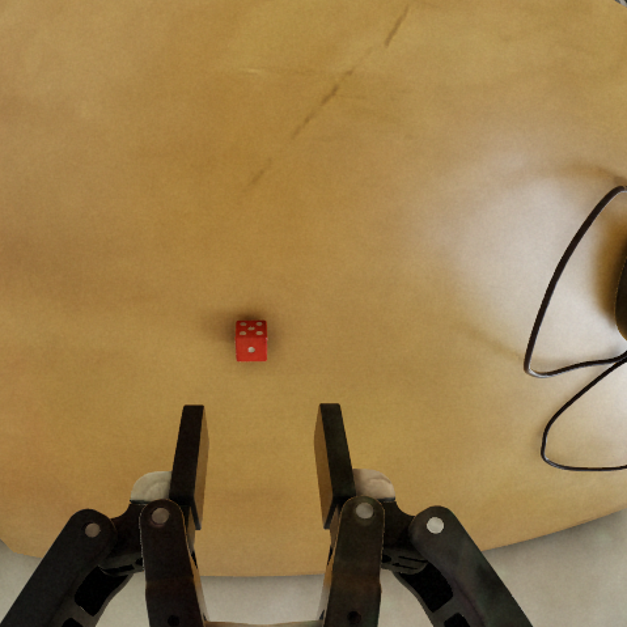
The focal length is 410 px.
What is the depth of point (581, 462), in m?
0.283
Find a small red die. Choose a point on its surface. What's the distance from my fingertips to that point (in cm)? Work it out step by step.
Where the fingertips would meet: pixel (261, 420), depth: about 14.3 cm
Small red die: pixel (255, 351), depth: about 18.5 cm
Forward = object depth - fingertip depth = 18.5 - 14.3 = 4.2 cm
Right of the fingertips: about -0.2 cm
Down from the fingertips: about -2.3 cm
Straight-line distance = sqrt(forward^2 + right^2 + down^2) = sqrt(4.2^2 + (-0.2)^2 + (-2.3)^2) = 4.8 cm
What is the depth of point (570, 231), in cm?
16.3
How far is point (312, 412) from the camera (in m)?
0.230
